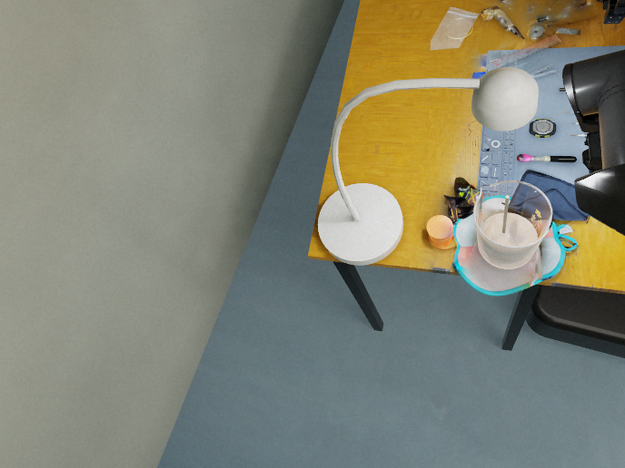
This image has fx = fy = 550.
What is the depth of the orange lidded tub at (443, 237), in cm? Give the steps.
Actual size ≈ 6.9 cm
Opposite edges: (438, 215), (442, 250)
Size in pixels = √((442 − 438)² + (250 − 215)²) = 35 px
Distance = focal length × actual size / size in pixels = 550 × 6.9 / 35 = 108.4 cm
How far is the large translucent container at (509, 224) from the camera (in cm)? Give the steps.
Actual size ≈ 11.5 cm
Opposite edges: (476, 224), (551, 224)
Size in pixels = 551 − 476 = 75 px
Distance = focal length × actual size / size in pixels = 550 × 11.5 / 75 = 84.3 cm
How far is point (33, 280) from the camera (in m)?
1.173
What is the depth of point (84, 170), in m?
1.242
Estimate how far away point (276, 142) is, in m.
2.145
